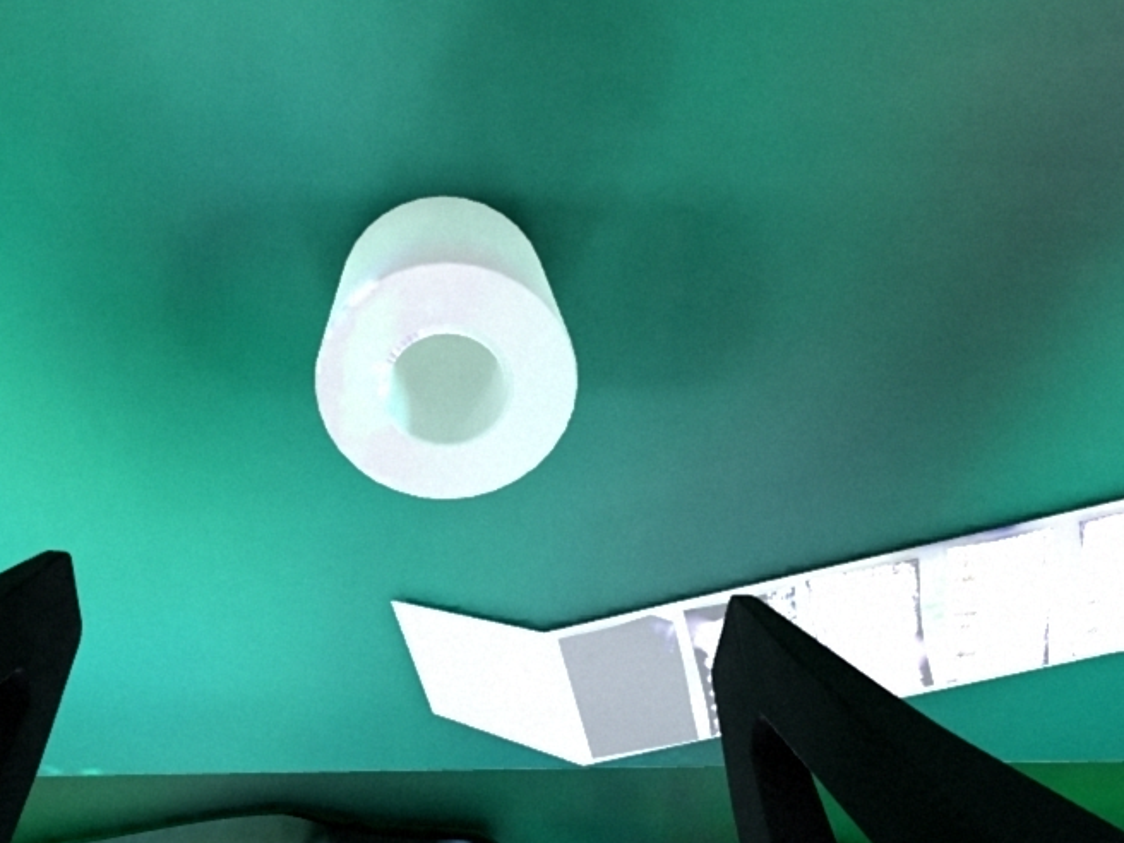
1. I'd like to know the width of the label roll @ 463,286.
about 0.056 m
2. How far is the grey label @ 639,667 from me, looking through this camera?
about 0.300 m
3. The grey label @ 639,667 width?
about 0.038 m
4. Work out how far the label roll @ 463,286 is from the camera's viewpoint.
about 0.187 m
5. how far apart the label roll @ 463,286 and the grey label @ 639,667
about 0.175 m
